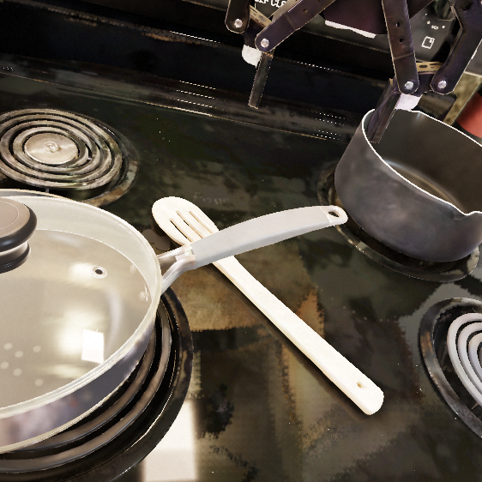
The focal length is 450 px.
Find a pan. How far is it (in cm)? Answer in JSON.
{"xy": [270, 224], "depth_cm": 37.6}
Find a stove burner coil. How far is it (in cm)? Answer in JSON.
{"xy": [118, 429], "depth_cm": 31.0}
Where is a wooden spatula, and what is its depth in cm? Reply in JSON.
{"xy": [334, 367], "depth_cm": 39.9}
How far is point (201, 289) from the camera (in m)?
0.432
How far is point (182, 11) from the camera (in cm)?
62.1
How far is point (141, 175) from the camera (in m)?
0.523
